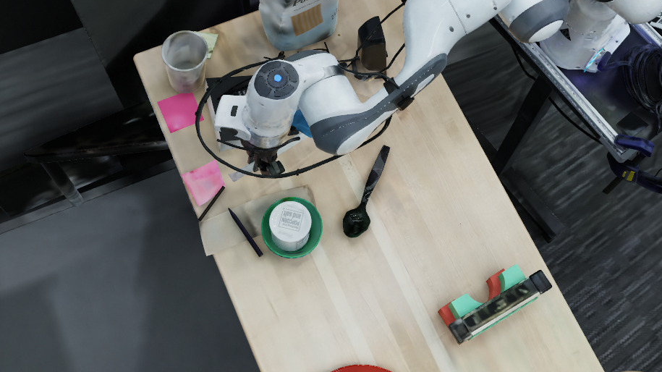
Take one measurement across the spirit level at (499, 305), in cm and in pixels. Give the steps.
Real size ≈ 21.4 cm
Endpoints: (452, 335), (546, 277)
Size in pixels = sqrt((546 - 452)^2 + (335 - 277)^2) = 110 px
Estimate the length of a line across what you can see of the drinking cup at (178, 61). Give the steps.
Real size ≈ 8.2 cm
Endpoints: (164, 61), (206, 61)
Size in pixels = 206 - 164 = 42 px
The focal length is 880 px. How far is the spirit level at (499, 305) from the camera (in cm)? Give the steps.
Depth = focal length * real size / size in pixels = 880 * 21.4 / 110 = 171.2 cm
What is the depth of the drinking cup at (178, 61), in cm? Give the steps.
Depth = focal length * real size / size in pixels = 880 * 8.2 / 42 = 171.8 cm
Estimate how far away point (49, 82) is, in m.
2.95
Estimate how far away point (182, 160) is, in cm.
180.1
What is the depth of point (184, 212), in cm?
279.7
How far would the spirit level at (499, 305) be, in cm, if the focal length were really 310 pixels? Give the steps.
Depth = focal length * real size / size in pixels = 310 * 21.4 / 110 = 60.3 cm
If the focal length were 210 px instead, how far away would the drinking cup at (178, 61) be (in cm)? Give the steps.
Depth = focal length * real size / size in pixels = 210 * 8.2 / 42 = 41.0 cm
